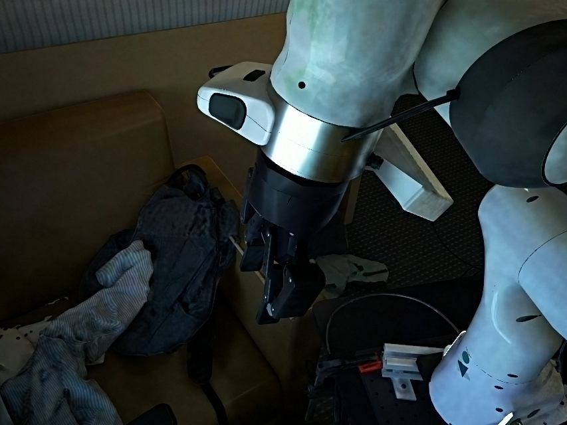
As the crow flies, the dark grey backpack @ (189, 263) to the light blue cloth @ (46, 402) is 0.41 meters.
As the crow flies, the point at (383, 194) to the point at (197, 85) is 1.20 meters.
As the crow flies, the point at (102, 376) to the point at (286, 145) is 1.06 meters.
